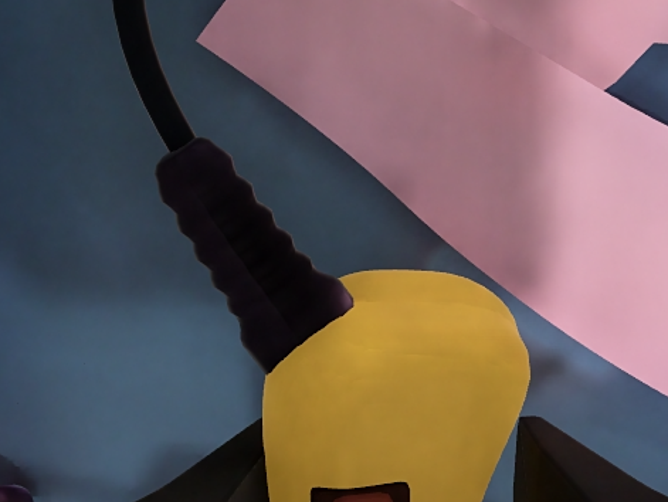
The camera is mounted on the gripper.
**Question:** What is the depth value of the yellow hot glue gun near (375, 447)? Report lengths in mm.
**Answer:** Approx. 92 mm.

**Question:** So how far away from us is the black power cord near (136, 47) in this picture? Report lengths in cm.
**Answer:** Approx. 9.2 cm.

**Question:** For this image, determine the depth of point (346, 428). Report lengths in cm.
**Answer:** Approx. 9.1 cm.

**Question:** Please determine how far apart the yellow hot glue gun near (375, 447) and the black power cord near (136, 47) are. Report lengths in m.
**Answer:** Approx. 0.045 m.

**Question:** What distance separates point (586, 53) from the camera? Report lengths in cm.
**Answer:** Approx. 13.8 cm.

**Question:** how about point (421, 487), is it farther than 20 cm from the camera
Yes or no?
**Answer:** No.

